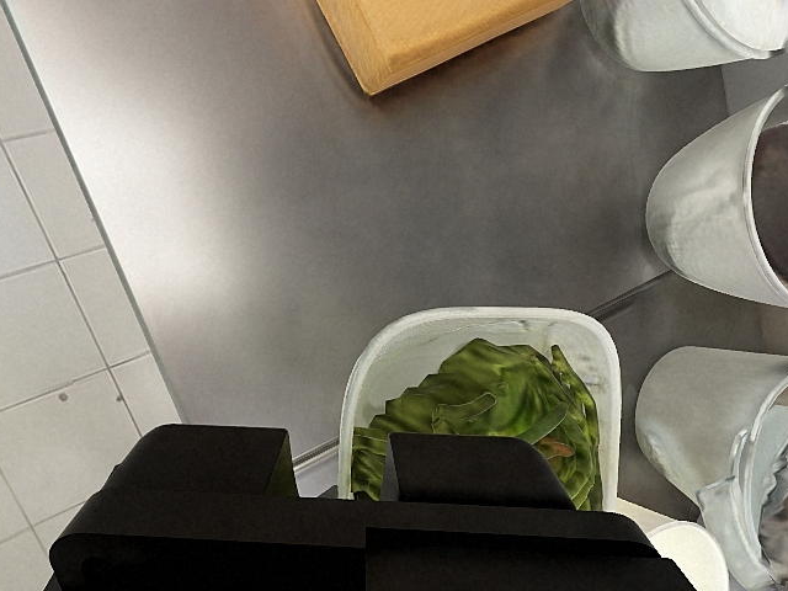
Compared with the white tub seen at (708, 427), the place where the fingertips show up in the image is lower.
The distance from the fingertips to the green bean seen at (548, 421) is 0.086 m.
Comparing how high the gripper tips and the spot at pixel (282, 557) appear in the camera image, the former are higher.
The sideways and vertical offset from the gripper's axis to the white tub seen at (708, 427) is 0.274 m right and 0.067 m down.
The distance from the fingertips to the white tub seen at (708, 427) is 0.310 m.
